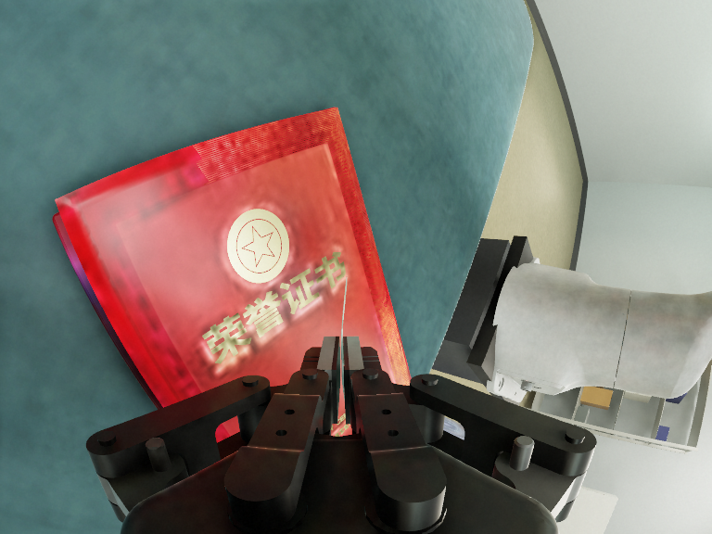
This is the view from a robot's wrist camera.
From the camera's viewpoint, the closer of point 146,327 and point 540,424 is point 540,424.
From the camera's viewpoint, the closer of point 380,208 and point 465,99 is point 380,208.
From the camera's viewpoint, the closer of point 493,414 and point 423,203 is point 493,414.
